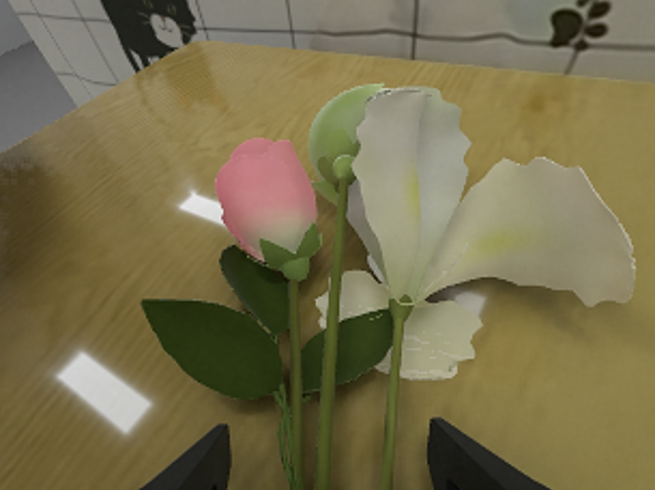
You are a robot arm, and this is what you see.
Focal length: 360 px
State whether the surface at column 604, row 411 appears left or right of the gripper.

right

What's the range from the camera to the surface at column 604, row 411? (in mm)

roughly 122 mm

